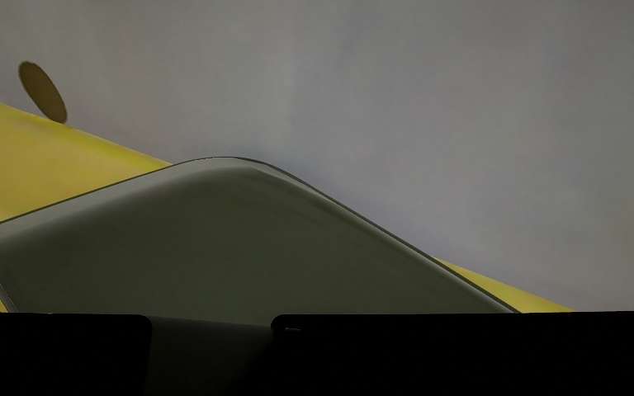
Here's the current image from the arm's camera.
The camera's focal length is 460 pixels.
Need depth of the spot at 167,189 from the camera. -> 0.138 m
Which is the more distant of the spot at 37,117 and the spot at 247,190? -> the spot at 37,117
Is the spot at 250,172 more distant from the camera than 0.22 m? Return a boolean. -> false
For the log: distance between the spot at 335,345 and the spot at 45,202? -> 0.146 m
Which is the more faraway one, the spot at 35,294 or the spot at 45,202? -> the spot at 45,202
